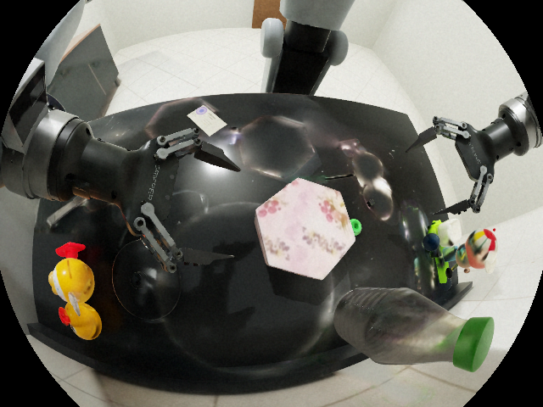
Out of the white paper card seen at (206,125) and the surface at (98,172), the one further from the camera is the white paper card seen at (206,125).
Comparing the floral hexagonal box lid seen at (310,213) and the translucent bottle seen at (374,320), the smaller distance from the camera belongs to the translucent bottle.
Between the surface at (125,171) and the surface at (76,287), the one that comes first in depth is the surface at (125,171).
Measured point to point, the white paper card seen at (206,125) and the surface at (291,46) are 36.9 cm apart.
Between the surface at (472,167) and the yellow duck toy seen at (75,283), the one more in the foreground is the surface at (472,167).
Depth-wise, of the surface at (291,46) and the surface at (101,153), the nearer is the surface at (101,153).
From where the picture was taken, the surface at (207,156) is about 20.0 cm away.
